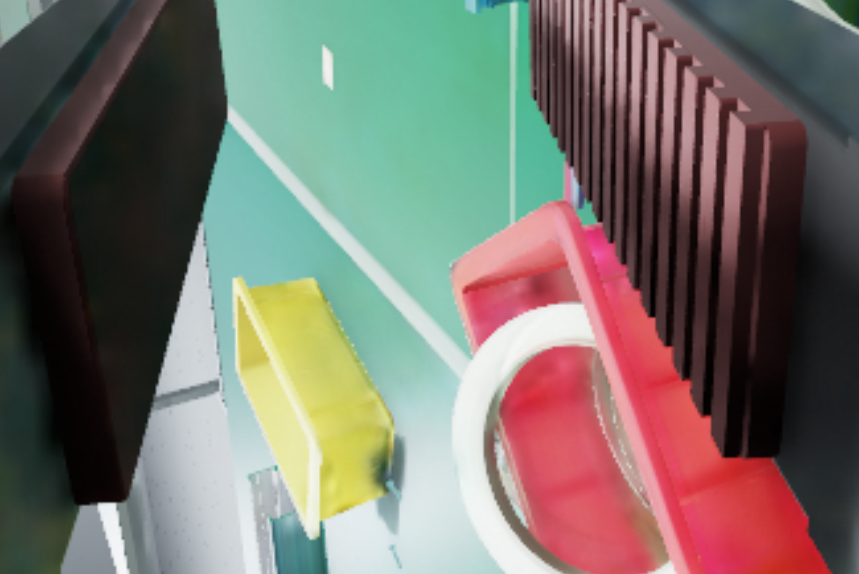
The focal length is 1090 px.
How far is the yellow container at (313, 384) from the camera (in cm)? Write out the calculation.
Actual size ≈ 15.5 cm
Edges: (266, 285), (362, 505)
Apparent size = √((362 - 266)² + (505 - 285)²) = 240 px
Depth = focal length × actual size / apparent size = 1090 × 15.5 / 240 = 70.4 cm
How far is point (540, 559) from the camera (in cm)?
36.7
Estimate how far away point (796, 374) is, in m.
0.060
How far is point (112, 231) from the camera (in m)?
0.066
